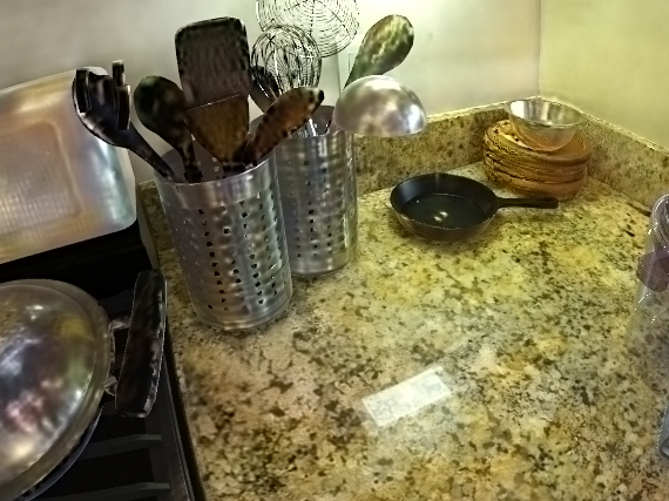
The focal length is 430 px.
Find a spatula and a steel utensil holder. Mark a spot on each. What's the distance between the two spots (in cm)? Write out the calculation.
Spatula: at (231, 122), depth: about 39.7 cm
Steel utensil holder: at (254, 300), depth: about 42.7 cm
Gap across the image: about 17.6 cm
Depth gap = 42.7 - 39.7 = 3.0 cm
Total distance = sqrt(gap across the image^2 + depth gap^2) = sqrt(17.6^2 + 3.0^2) = 17.9 cm
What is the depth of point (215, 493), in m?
0.285
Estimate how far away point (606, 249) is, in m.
0.472
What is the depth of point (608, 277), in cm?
42.7
